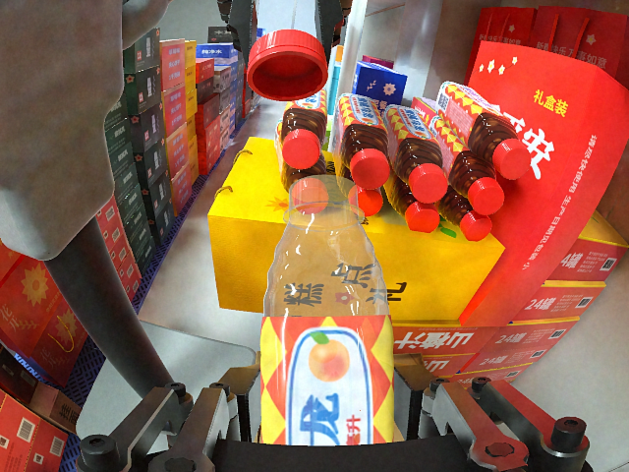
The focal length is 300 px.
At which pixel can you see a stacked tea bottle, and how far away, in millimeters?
[457, 103], 323 millimeters

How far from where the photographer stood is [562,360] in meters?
0.50

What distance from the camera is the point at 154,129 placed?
55.32 inches

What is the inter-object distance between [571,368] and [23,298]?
168.7 centimetres

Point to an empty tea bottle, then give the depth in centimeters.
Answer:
(323, 241), 11.7 centimeters

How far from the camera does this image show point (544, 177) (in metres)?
0.27

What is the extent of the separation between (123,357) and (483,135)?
2.573 feet

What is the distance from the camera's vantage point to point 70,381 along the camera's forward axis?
0.94m

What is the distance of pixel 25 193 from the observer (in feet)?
0.79

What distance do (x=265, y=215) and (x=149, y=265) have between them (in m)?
1.59

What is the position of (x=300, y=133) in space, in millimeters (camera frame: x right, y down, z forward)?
(-14, -102, 286)

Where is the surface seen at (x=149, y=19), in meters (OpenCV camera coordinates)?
(-0.288, -0.379, 0.370)

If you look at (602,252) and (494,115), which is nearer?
(494,115)

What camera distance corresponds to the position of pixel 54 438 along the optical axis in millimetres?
656

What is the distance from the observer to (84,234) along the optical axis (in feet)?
1.25

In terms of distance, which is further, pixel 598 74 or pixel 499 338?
pixel 499 338

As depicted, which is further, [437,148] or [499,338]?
[499,338]

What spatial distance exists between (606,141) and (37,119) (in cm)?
64.1

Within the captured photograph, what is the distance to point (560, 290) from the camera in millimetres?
398
